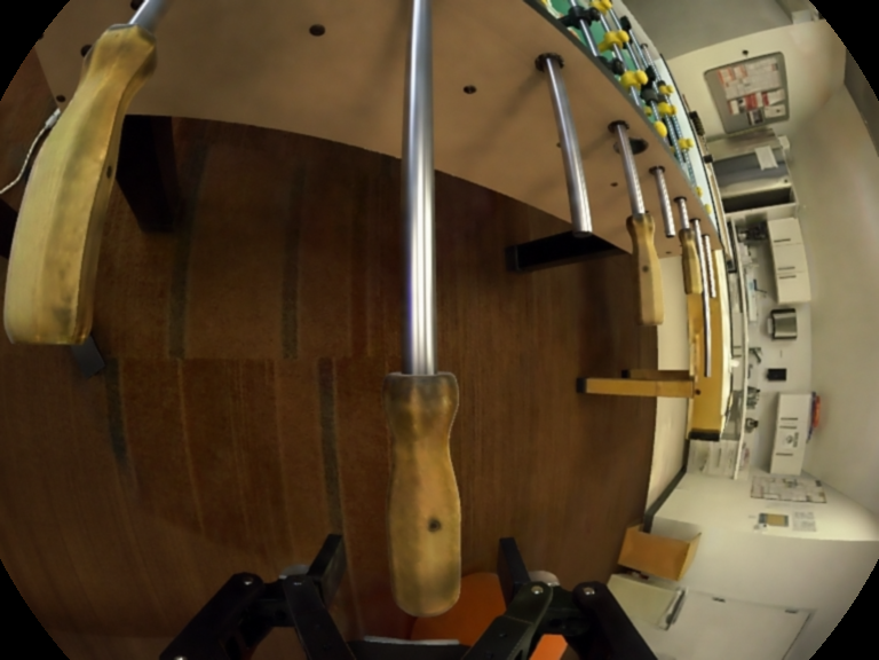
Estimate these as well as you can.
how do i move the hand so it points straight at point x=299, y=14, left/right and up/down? left by 10.5 centimetres, then up by 36.6 centimetres
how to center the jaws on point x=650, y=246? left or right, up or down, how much right by 23.8 centimetres, then up by 20.5 centimetres
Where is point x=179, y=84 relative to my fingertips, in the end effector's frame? left by 25.8 centimetres, then up by 36.3 centimetres, then forward by 5.0 centimetres
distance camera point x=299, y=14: about 17.6 centimetres
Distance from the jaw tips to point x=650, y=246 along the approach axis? about 15.9 centimetres
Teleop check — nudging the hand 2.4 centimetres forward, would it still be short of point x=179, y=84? yep
